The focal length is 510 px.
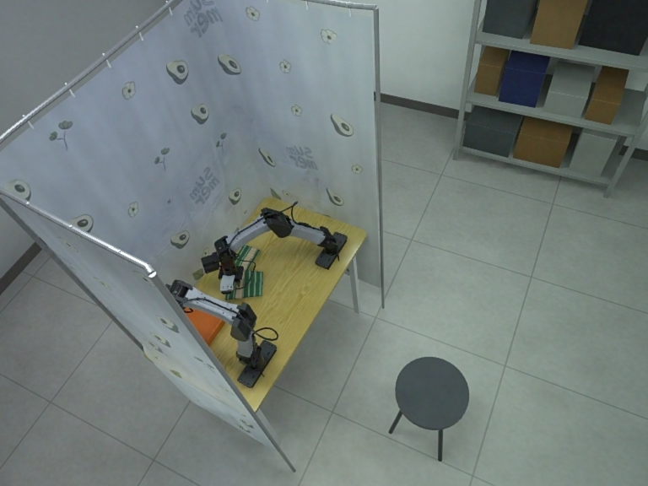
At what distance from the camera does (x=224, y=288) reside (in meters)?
2.122

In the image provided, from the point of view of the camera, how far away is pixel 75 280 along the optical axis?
1749 mm

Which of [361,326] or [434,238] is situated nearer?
[361,326]

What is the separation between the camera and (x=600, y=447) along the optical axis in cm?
244.3

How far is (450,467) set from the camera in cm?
246.1

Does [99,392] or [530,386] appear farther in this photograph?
[99,392]

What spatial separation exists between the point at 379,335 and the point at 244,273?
97.5cm

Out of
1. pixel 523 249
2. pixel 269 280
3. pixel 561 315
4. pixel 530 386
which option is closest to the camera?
pixel 269 280

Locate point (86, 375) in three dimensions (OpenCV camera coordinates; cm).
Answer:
(-138.3, 77.4, 295.0)

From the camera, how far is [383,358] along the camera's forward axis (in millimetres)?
2820

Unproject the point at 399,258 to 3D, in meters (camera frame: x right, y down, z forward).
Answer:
(0.475, 0.098, 3.188)

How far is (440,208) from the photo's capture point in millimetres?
3381

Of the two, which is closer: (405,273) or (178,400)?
(178,400)

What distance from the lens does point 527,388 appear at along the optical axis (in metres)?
2.641

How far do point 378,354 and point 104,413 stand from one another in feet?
5.105

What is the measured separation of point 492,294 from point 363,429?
109.0 cm

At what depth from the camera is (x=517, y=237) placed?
10.449 ft

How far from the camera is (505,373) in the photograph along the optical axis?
2699 mm

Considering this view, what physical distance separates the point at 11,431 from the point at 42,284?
3.154 ft

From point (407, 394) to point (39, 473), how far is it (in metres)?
1.982

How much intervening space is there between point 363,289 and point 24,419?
205.4 centimetres

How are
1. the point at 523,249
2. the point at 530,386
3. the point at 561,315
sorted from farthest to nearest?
the point at 523,249
the point at 561,315
the point at 530,386

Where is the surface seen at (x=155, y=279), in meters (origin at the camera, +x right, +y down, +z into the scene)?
(-0.340, 0.074, 1.024)
